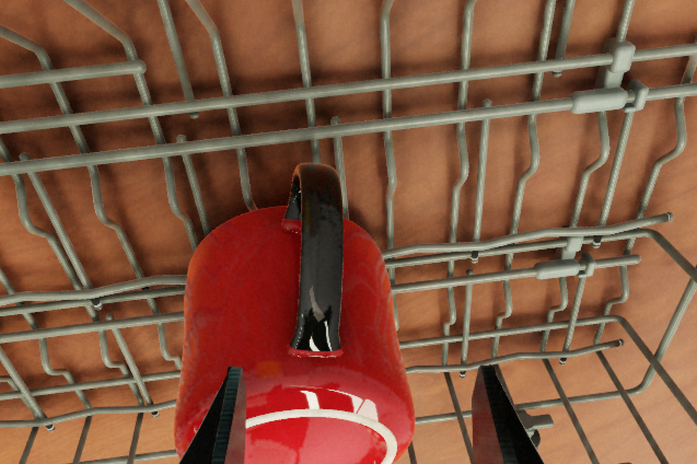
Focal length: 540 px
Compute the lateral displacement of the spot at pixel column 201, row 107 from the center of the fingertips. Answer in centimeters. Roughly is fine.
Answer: 5 left
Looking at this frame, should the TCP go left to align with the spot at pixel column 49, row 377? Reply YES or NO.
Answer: YES.
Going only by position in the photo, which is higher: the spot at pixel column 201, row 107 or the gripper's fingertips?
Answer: The spot at pixel column 201, row 107.
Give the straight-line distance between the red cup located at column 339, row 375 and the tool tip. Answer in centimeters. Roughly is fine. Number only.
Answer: 4
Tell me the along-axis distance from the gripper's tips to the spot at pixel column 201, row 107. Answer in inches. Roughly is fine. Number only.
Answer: 4
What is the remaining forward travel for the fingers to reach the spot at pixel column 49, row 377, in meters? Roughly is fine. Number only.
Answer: 0.13
